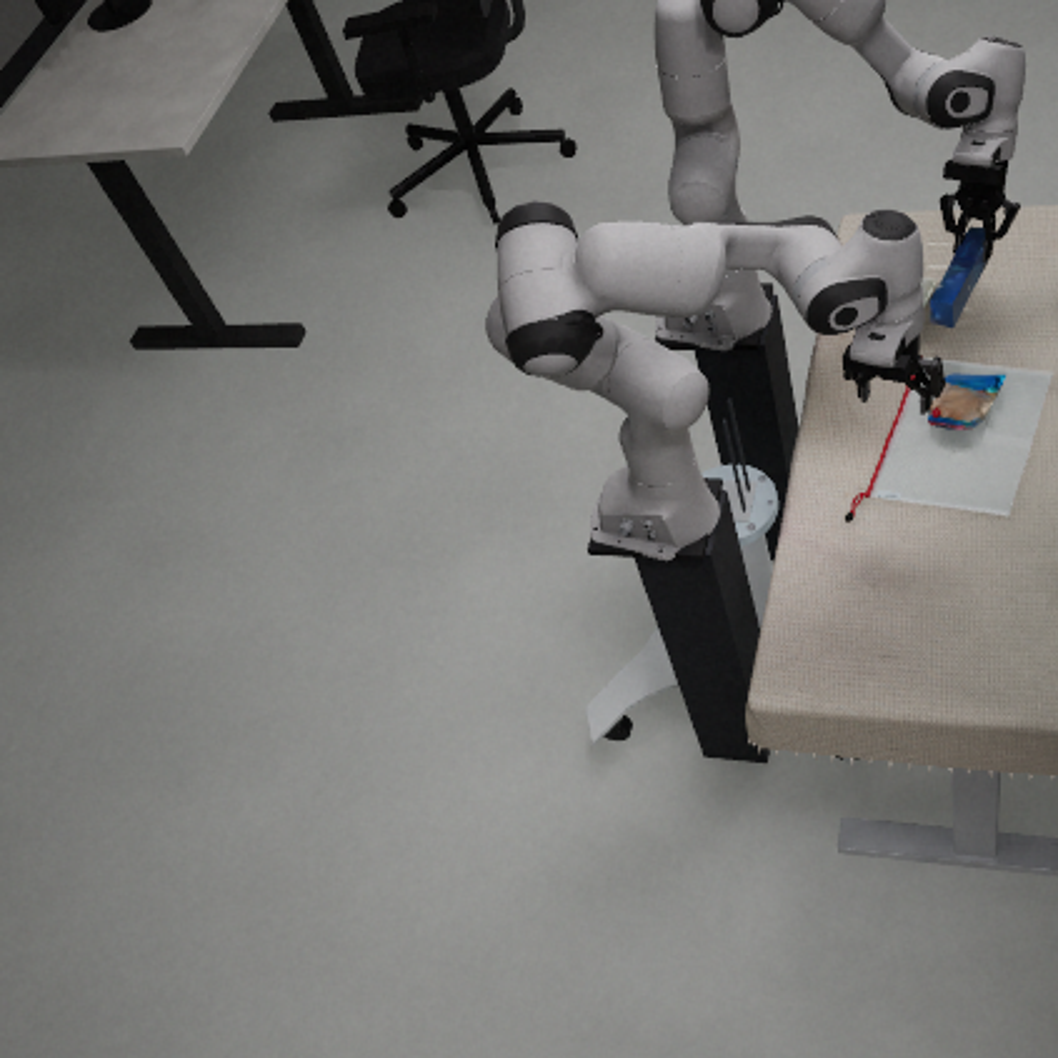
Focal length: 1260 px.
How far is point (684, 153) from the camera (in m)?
2.089
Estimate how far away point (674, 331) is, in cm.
240.5
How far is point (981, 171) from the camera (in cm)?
203.2
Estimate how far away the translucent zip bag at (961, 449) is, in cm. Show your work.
Actual size ≈ 23.6 cm
Endpoints: (890, 427), (1022, 469)
Size in pixels = √((1022 − 890)² + (469 − 427)²) = 139 px
Depth = focal length × actual size / size in pixels = 1260 × 23.6 / 139 = 213.9 cm
